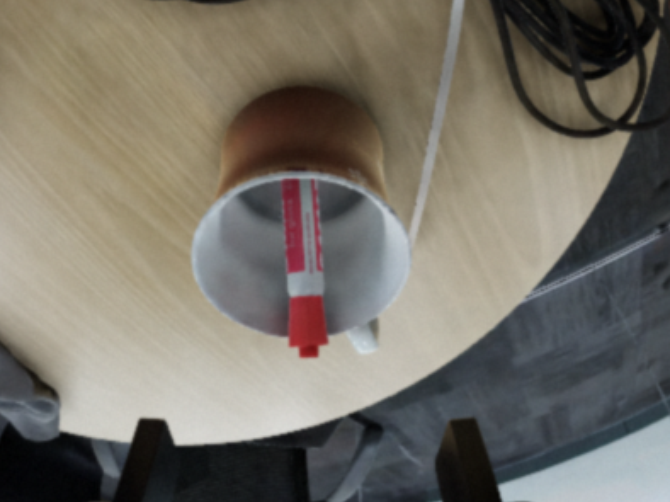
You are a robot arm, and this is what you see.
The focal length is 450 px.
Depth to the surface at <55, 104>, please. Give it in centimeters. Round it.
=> around 22 centimeters
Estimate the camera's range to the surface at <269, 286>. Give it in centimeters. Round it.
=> around 22 centimeters
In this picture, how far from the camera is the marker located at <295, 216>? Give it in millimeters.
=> around 205 millimeters
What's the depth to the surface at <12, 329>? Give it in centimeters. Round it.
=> around 35 centimeters
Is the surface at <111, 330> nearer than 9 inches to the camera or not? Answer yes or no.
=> no
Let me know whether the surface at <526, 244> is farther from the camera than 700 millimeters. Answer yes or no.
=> no
